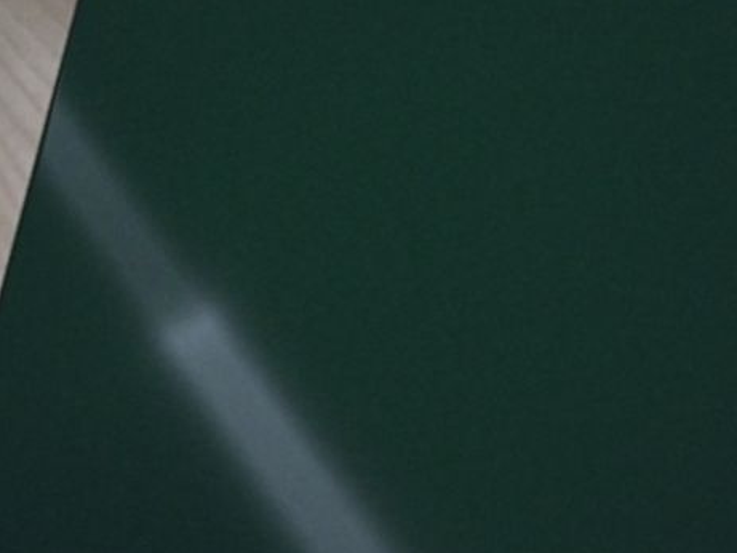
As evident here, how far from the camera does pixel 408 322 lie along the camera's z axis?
8.4 centimetres

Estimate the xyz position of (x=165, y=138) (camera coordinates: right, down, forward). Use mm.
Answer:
(-19, -13, 96)

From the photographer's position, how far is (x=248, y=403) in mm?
80

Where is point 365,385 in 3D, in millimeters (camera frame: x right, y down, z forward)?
(0, 9, 80)

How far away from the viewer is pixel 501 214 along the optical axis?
0.295 ft

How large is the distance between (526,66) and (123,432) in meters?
0.052

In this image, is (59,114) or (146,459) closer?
(146,459)

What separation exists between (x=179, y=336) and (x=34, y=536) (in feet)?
0.060

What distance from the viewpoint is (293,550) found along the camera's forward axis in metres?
0.073

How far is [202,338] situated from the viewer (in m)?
0.083

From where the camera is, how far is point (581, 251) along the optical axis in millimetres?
87

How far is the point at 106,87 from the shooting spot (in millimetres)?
100

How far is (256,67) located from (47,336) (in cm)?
3.4

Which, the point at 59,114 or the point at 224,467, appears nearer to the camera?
the point at 224,467

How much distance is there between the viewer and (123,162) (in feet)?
0.309

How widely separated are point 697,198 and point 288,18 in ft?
0.148

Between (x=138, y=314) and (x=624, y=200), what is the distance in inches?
1.70

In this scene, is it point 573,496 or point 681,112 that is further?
point 681,112

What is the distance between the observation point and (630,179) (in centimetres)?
9.2

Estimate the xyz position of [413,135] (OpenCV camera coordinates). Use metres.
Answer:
(0.004, -0.013, 0.096)
